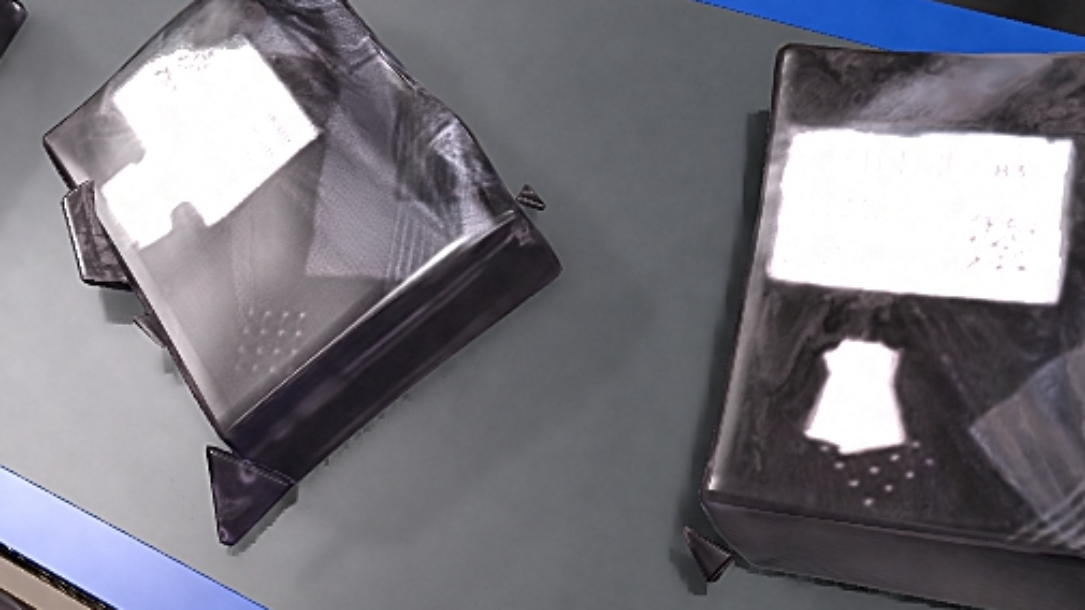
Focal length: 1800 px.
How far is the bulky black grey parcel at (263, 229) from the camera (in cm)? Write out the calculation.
Real span ~ 24.8 cm
Endpoints: (143, 330), (430, 92)
Span in pixels = sqrt((430 - 143)**2 + (330 - 92)**2) = 373 px
Depth = focal length * real span / span in pixels = 1800 * 24.8 / 373 = 119.7 cm
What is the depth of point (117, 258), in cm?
122.3
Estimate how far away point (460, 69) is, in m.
1.307
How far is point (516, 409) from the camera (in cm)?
118.0
